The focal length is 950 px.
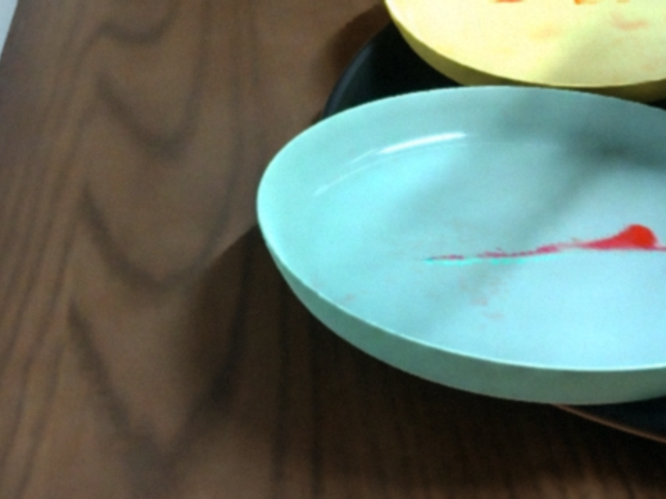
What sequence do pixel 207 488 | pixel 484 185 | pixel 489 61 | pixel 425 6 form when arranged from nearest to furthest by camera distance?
pixel 207 488 < pixel 484 185 < pixel 489 61 < pixel 425 6

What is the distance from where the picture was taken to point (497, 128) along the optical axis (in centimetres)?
39.9

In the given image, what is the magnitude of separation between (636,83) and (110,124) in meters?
0.26

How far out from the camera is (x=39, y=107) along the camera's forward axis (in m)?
0.52

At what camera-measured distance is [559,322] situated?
292mm

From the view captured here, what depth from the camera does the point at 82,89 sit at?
52.7 cm

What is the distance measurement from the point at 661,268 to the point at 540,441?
0.244 feet

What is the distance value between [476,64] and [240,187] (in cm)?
12.3

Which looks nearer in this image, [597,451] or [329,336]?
[597,451]

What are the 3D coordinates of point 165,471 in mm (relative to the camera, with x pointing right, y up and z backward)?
(-53, -71, -302)

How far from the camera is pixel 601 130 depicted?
38.9 cm

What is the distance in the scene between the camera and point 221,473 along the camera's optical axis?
0.978 feet

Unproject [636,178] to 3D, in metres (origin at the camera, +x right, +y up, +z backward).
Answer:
(0.117, 0.028, -0.370)

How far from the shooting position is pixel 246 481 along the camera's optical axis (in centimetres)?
29.4

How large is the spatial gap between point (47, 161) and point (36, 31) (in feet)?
0.56

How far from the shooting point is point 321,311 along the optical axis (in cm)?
27.6

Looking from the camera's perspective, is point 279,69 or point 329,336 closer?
point 329,336
